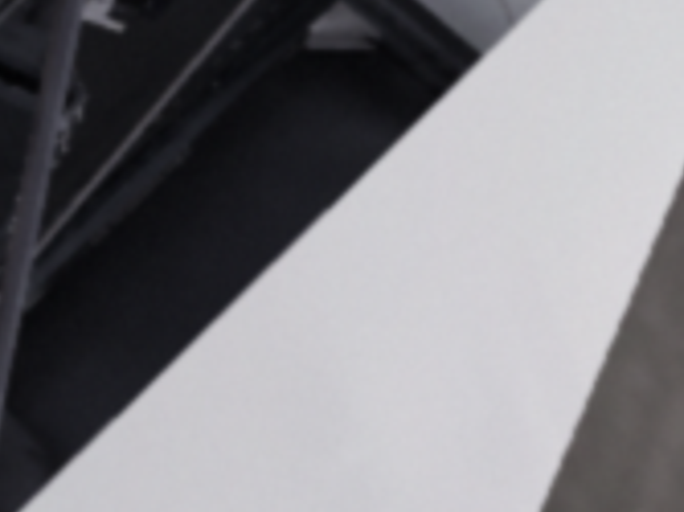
- Camera distance of the surface at (x=198, y=309) (centimeters)? Round it. Digits only.
= 228
- How far is the surface at (x=198, y=198) away from the surface at (x=342, y=149) (centimeters)? Round it. Digits only.
= 9
- Depth reading at the surface at (x=342, y=149) (centimeters)? Round it. Digits only.
= 234
- Range to the surface at (x=198, y=198) (centimeters)? Round it. Digits only.
= 231
- Estimate depth: the surface at (x=215, y=149). [centimeters] Round it. Digits only.
= 232
- Depth to the surface at (x=239, y=26), please. [centimeters] Round it. Digits only.
= 236
- Range to the surface at (x=161, y=358) (centimeters)? Round it. Digits only.
= 227
